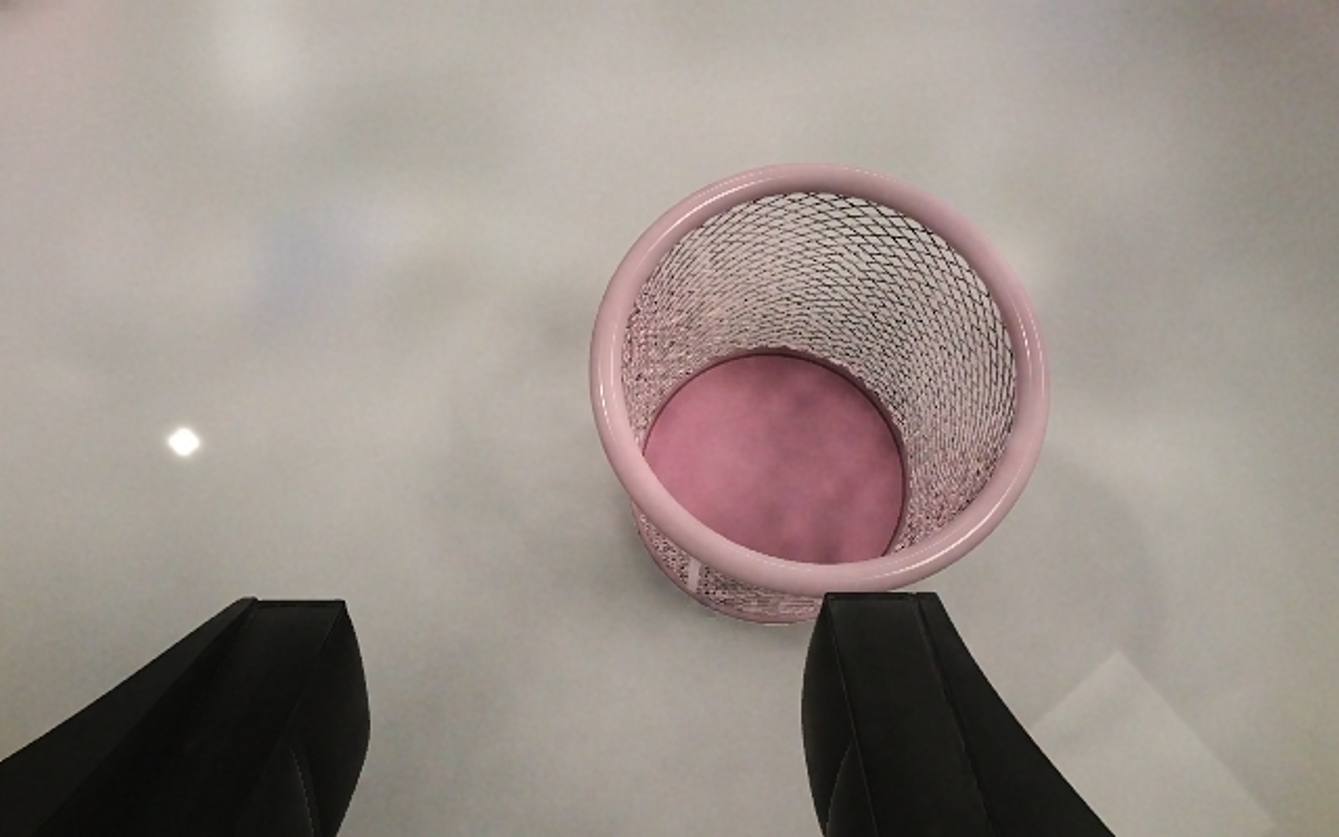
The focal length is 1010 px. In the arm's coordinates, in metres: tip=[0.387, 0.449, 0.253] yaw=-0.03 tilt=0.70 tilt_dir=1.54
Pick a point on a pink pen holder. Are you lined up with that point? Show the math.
Pink pen holder: pixel (777, 499)
Going straight down, the gripper lands at: (633, 698)
Gap right in the picture ~ 0.039 m
Gap up in the picture ~ 0.053 m
Picture right, in the arm's axes = (cos(yaw), sin(yaw)) = (cos(-0.03), sin(-0.03)) = (1.000, -0.030)
Picture up, in the arm's axes = (-sin(yaw), cos(yaw)) = (0.030, 1.000)
Move = gap right * picture right + gap up * picture up = 0.039 * (1.000, -0.030) + 0.053 * (0.030, 1.000) = (0.041, 0.052) m
Goal = tip + move = (0.387, 0.449) + (0.041, 0.052) = (0.428, 0.501) m
Distance to move = sqrt(0.041**2 + 0.052**2) = 0.066 m
Lined up (within 0.02 m)? 0.066 >= 0.02, so no
